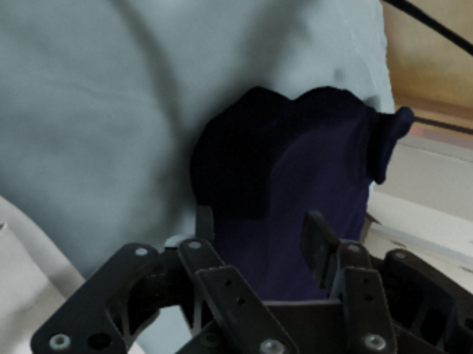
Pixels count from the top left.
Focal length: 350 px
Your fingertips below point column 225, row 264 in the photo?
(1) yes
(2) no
2
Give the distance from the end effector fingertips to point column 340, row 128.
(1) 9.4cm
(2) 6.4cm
1
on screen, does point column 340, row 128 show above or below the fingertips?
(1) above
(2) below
1
